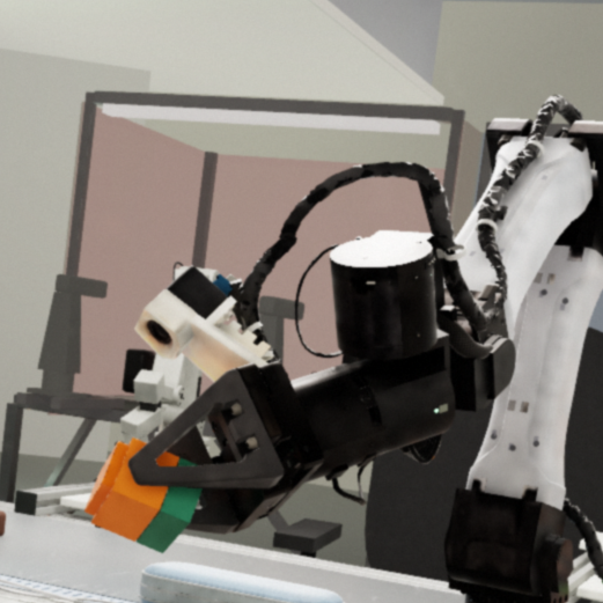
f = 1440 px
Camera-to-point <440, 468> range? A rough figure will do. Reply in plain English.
Its depth is about 2.7 meters.

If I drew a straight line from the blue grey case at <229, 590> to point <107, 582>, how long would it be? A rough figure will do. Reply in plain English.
About 0.2 meters, straight-line.

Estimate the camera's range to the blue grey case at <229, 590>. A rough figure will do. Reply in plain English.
Maybe 1.2 meters.

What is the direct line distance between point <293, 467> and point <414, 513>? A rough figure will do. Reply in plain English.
Around 2.0 meters.

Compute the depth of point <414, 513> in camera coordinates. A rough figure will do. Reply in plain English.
Roughly 2.7 meters from the viewpoint.

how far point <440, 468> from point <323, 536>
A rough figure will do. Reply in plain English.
My estimate is 0.3 meters.

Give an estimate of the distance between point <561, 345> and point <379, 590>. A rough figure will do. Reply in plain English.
It comes to 0.5 meters.

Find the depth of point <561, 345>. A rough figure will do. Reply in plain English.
Maybe 1.1 meters.

